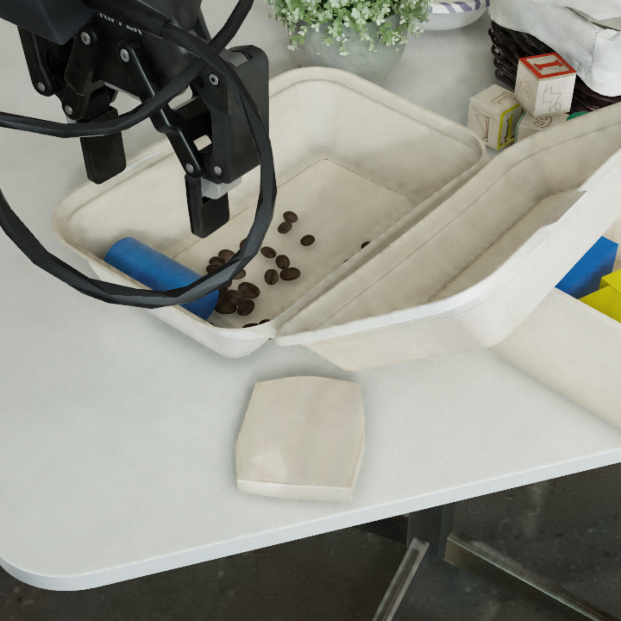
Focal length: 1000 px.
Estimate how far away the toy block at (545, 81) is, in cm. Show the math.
Actual size: about 4.5 cm
Edge pixels: (540, 117), (549, 53)
Apparent size = sqrt((549 - 540)^2 + (117 - 53)^2) = 65 px
Distance from the camera = focal length * actual size / apparent size = 1000 * 4.5 / 65 = 69.2 cm
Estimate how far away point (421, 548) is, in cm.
115.4
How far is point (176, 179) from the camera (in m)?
0.604
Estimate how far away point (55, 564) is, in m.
0.435
